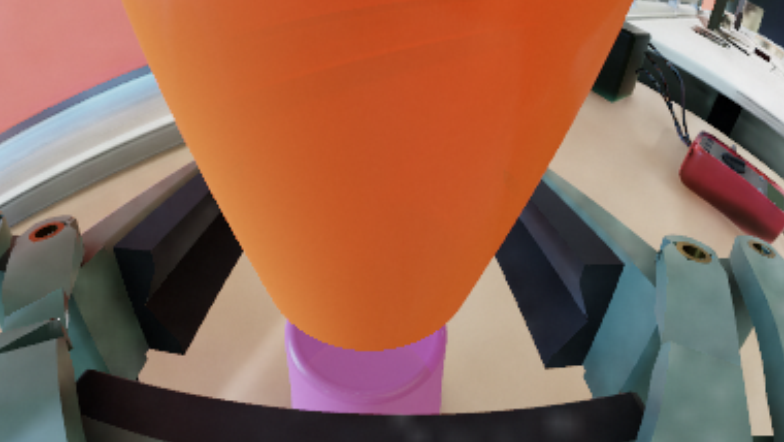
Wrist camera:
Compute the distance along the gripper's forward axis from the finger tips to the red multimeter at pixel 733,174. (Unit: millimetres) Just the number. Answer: 159
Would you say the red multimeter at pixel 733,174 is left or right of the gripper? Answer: right
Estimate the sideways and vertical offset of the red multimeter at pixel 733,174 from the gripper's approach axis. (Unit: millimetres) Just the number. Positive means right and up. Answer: 353, -38
